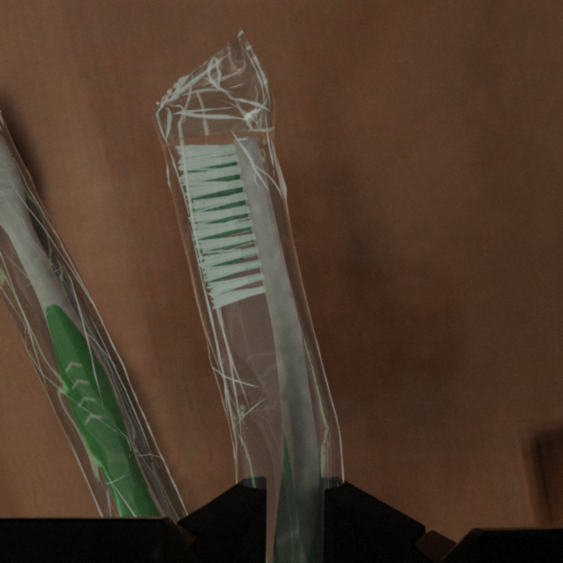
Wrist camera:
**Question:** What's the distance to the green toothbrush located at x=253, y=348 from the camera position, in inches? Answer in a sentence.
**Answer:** The camera's distance to the green toothbrush located at x=253, y=348 comes out to 4 in.

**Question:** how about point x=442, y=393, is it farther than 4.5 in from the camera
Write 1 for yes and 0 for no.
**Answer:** 1

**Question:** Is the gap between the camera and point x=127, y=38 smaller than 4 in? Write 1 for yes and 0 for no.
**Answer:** 0

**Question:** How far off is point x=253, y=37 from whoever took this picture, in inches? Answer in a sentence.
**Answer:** Looking through the camera, point x=253, y=37 is about 5 in away.

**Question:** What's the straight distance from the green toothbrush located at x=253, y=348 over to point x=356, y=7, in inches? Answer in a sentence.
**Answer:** Measured in 3D, the distance from the green toothbrush located at x=253, y=348 to point x=356, y=7 is 4 in.

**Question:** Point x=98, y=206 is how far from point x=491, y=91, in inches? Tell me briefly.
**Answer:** Straight-line distance, point x=491, y=91 to point x=98, y=206: 4 in.

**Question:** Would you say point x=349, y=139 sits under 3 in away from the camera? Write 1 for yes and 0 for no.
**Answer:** 0

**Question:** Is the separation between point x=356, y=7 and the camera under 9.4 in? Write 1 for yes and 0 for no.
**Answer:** 1

